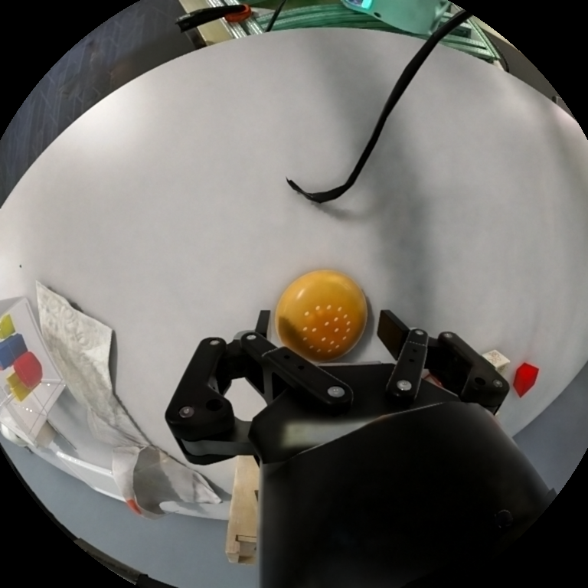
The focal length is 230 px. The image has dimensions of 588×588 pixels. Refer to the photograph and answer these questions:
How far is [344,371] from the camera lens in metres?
0.091

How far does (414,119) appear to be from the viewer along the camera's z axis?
13.1 cm

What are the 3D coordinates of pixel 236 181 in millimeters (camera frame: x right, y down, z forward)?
(-40, -79, 145)

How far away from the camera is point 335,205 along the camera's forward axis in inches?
6.05

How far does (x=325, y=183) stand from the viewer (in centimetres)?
14.8

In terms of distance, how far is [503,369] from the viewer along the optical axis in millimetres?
180

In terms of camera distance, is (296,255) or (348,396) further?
(296,255)

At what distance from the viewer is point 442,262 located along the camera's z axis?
0.557 feet

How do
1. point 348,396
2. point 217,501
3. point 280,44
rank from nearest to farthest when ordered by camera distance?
point 348,396 → point 280,44 → point 217,501

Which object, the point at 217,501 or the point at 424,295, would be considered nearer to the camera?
the point at 424,295

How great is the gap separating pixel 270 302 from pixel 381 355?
11.3cm

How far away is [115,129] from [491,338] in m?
0.451

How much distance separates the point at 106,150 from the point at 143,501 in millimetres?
599

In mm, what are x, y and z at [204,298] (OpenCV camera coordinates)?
(-70, 4, 171)

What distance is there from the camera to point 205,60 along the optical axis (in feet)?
0.352

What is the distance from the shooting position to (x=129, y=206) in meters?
0.144

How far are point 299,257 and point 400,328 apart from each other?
8.5 cm
